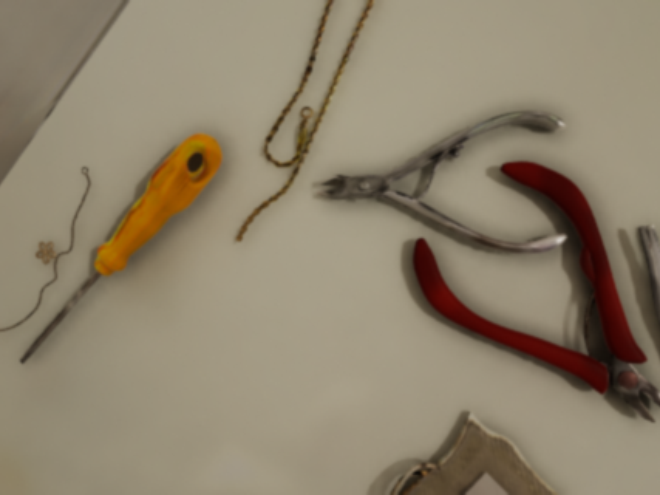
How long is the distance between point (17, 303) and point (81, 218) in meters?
0.061

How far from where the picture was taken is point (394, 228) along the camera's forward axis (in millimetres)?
229

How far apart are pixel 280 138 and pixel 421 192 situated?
73 mm

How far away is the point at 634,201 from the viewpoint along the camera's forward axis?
211 mm

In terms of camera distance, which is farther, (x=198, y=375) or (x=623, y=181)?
(x=198, y=375)

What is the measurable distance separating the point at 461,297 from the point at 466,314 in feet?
0.035

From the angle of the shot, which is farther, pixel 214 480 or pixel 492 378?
pixel 214 480

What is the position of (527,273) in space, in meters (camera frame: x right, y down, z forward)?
(0.087, 0.011, 0.219)

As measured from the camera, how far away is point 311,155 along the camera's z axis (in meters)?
0.236

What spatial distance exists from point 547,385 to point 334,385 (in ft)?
0.310

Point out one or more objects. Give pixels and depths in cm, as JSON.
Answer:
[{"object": "beige fabric pouch", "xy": [444, 478], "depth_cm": 22.1}, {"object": "gold rope chain", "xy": [354, 37], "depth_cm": 23.0}, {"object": "silver nipper pliers", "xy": [444, 150], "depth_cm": 21.9}, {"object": "red handled pliers", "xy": [617, 327], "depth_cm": 20.4}, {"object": "yellow handled screwdriver", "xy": [147, 220], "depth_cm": 23.5}]

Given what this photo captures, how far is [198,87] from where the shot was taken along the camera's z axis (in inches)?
9.73

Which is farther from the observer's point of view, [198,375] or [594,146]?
[198,375]

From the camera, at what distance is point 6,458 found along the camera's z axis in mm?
265

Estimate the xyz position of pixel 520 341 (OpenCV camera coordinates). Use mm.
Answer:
(81, 40, 211)

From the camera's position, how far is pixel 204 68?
9.71 inches

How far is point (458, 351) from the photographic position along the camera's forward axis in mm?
223

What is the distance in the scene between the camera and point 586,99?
0.215 m
